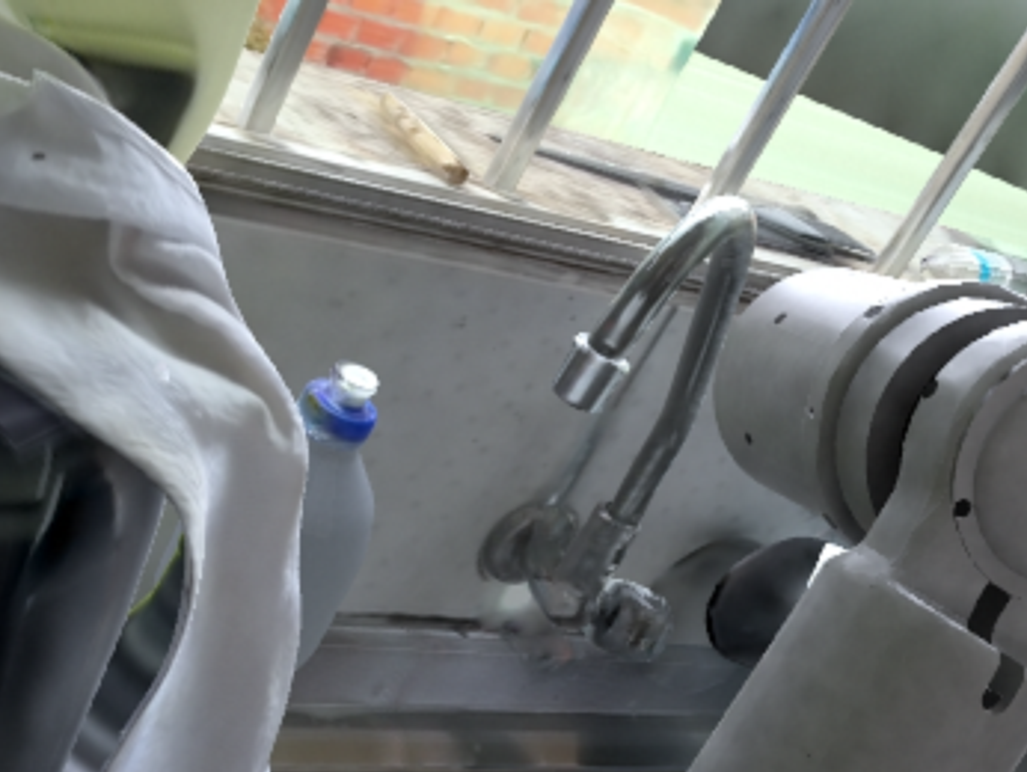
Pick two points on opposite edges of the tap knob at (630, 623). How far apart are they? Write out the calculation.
True span ≈ 3.7 cm
Edges: (599, 608), (667, 641)
Span in pixels = √((667 - 599)² + (641 - 608)²) = 76 px
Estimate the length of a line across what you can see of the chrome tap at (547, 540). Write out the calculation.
True span ≈ 5.7 cm
Edges: (513, 516), (608, 582)
Span in pixels = √((608 - 513)² + (582 - 516)²) = 116 px
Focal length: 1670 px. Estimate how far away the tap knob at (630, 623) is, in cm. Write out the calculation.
Depth = focal length · true span / span in pixels = 1670 · 3.7 / 76 = 81.3 cm
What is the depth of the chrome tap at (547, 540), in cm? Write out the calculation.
Depth = focal length · true span / span in pixels = 1670 · 5.7 / 116 = 82.1 cm
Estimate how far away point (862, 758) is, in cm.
31.5
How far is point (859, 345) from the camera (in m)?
0.356
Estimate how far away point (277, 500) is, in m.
0.430
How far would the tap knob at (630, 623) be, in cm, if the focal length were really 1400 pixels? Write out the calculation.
Depth = focal length · true span / span in pixels = 1400 · 3.7 / 76 = 68.2 cm
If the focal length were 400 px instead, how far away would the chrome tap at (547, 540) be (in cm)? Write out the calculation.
Depth = focal length · true span / span in pixels = 400 · 5.7 / 116 = 19.7 cm
